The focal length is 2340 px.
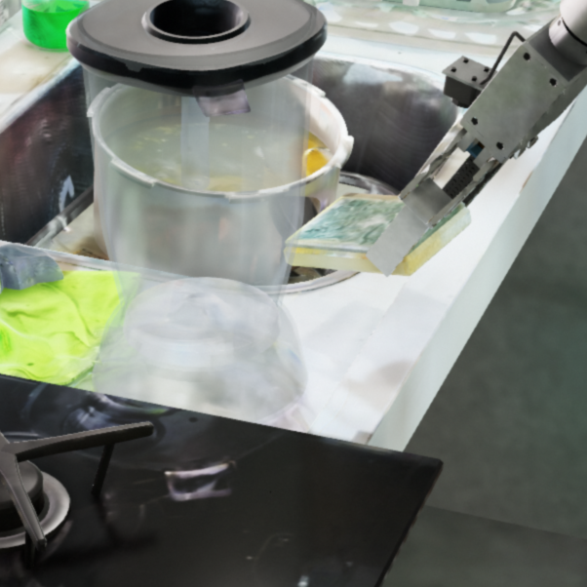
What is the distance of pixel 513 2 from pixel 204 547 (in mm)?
923

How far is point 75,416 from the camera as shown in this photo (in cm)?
150.8

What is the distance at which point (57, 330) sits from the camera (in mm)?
1661

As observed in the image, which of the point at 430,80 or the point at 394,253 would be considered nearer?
the point at 394,253

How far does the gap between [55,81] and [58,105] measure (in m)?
0.022

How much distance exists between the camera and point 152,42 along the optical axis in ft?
4.778

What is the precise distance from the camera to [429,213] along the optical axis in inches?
60.20

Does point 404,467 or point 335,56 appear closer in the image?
point 404,467

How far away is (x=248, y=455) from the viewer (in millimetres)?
1470

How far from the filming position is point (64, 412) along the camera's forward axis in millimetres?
1512

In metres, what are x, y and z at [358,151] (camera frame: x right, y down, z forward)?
(0.059, -0.128, 2.107)

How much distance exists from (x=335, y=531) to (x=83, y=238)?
2.178 feet

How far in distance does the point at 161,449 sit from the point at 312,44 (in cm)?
27.2

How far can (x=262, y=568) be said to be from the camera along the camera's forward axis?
1.368 m

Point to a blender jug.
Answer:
(218,152)

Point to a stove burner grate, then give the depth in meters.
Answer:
(2, 456), 1.387 meters

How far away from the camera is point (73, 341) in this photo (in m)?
1.647

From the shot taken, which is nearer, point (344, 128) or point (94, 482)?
point (94, 482)

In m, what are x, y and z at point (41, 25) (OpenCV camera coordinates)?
(-0.224, -0.238, 2.082)
